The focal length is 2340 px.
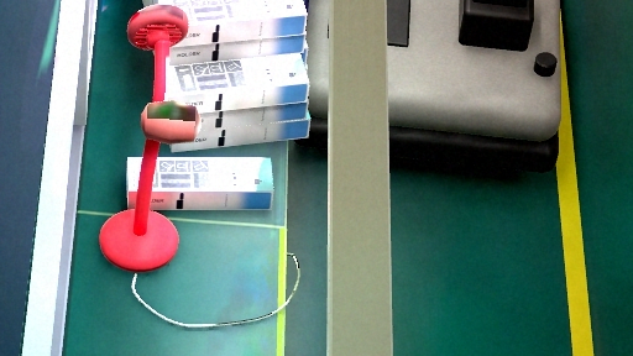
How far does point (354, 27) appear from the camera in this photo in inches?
81.67

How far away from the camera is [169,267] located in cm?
323.8

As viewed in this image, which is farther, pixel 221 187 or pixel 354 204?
pixel 221 187

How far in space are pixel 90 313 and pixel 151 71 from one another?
0.472m

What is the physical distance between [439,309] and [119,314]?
1.084 metres

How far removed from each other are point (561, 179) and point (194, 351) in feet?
4.609

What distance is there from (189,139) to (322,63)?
1.141 metres

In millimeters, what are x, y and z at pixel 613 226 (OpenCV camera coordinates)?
(548, 90, 4314)

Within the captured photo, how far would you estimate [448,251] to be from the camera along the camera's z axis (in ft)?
13.898

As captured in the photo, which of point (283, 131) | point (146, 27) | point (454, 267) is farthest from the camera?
point (454, 267)

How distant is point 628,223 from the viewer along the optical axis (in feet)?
14.186

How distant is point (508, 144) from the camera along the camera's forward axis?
168.05 inches

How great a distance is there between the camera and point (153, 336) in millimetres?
3154

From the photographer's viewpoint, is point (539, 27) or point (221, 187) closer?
point (221, 187)

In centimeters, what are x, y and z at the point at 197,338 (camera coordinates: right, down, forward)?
(-16.1, 21.6, 315.9)

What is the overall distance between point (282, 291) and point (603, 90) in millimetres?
1492

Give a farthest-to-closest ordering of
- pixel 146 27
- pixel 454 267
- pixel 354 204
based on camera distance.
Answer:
pixel 454 267, pixel 146 27, pixel 354 204

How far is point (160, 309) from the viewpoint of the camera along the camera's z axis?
318.6 cm

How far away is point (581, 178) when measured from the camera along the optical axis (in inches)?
172.79

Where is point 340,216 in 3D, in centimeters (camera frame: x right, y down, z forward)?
(2.0, 3.2, 192.2)

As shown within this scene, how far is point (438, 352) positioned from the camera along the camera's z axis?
407.7 centimetres

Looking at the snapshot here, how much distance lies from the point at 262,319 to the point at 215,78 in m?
0.364
